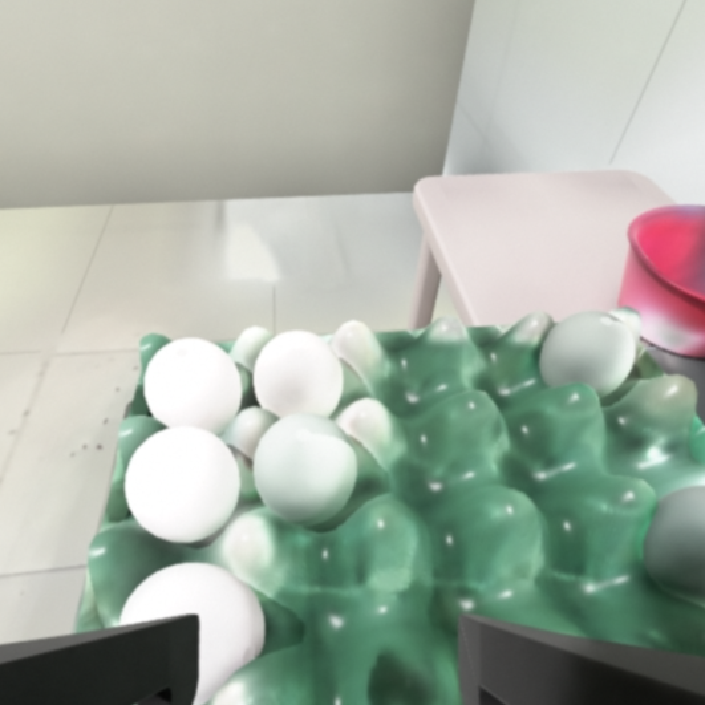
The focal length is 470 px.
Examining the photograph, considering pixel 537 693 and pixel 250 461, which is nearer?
pixel 537 693

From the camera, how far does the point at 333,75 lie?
1.630 meters

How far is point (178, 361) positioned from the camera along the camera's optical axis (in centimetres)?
19.9

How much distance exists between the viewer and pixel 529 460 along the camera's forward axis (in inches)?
8.99

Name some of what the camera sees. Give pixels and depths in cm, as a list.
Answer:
- egg [198, 494]: 16.8 cm

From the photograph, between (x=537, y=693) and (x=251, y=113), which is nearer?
(x=537, y=693)

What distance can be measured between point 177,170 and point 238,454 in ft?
6.078

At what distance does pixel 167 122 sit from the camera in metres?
1.665

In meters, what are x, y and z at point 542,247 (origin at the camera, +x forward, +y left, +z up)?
(0.480, -0.192, 0.105)

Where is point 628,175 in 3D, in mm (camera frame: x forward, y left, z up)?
(590, -342, 217)

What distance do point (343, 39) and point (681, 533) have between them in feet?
5.794

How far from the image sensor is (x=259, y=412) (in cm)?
20.3

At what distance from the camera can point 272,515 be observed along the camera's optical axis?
0.182 metres

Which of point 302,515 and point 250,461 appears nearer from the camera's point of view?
point 302,515

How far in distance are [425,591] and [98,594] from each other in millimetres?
120

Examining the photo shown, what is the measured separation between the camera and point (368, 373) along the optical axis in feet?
0.796

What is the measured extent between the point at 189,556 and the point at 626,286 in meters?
0.380

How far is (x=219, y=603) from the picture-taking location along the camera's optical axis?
0.490 ft
